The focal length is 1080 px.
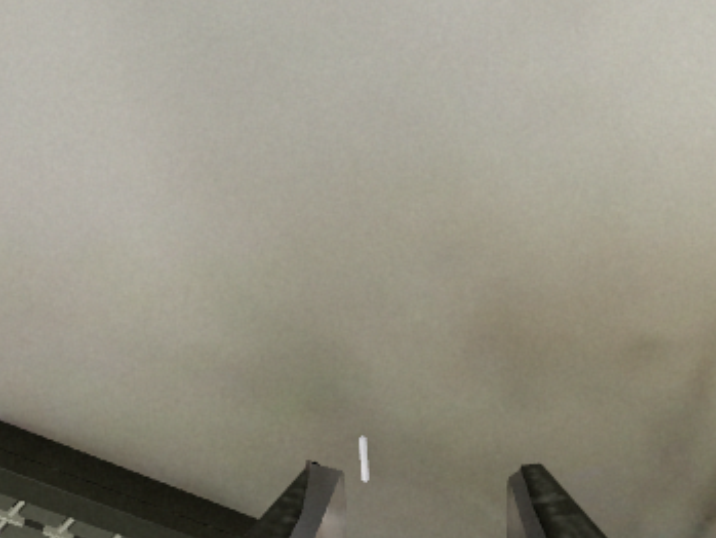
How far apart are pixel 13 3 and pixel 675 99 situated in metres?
0.073

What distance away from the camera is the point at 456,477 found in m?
0.171

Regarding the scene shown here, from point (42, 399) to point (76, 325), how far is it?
16mm

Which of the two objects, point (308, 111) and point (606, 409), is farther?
point (606, 409)

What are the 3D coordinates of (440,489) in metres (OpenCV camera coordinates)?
(0.013, 0.035, 0.173)

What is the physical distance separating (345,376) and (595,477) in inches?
1.86

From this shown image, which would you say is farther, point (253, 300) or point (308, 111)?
point (253, 300)

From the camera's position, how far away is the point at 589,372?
0.507 ft

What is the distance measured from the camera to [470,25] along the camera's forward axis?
116 millimetres

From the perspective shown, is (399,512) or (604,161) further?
(399,512)

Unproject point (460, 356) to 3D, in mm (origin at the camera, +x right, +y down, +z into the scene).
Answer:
(15, 12, 152)

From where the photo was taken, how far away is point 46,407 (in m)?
0.158

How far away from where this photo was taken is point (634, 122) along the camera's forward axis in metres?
0.125

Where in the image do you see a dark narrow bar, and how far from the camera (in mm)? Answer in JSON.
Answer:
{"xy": [48, 483], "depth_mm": 157}

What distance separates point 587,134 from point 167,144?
0.049 meters

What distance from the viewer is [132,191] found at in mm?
132

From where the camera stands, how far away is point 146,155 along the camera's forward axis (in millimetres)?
128

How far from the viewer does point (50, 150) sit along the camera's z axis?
0.419ft
